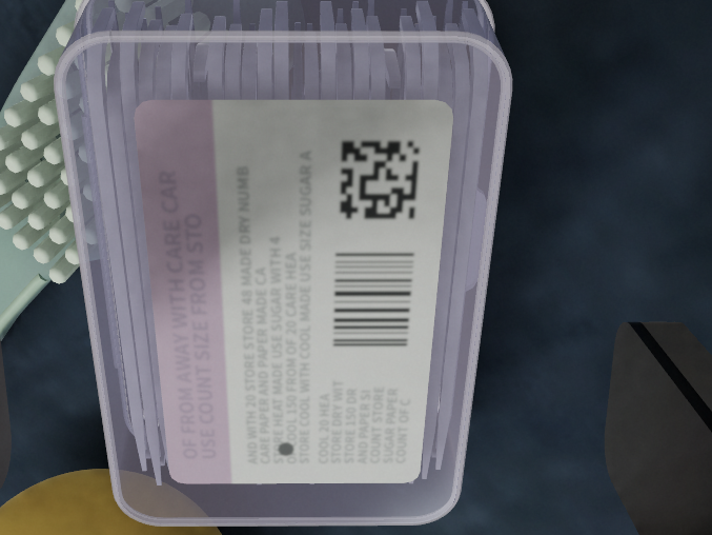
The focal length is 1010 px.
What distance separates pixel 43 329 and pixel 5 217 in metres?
0.047

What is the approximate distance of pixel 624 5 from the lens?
142mm

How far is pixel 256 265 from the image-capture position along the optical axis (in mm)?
141

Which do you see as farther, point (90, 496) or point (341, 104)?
point (90, 496)

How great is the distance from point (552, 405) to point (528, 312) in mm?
20

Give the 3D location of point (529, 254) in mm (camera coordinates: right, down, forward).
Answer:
(29, -2, 168)

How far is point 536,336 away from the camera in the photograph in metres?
0.177

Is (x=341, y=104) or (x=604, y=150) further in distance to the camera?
(x=604, y=150)

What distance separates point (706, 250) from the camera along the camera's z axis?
15.7 centimetres

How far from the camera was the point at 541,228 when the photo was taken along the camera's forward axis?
0.165 metres

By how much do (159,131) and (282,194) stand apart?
1.8 centimetres

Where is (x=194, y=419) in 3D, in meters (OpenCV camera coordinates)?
(-0.025, 0.024, 0.156)

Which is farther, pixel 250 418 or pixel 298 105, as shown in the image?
pixel 250 418

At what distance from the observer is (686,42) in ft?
0.465

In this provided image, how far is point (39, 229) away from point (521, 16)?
0.307ft

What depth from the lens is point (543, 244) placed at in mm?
167

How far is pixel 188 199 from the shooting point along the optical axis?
0.134m
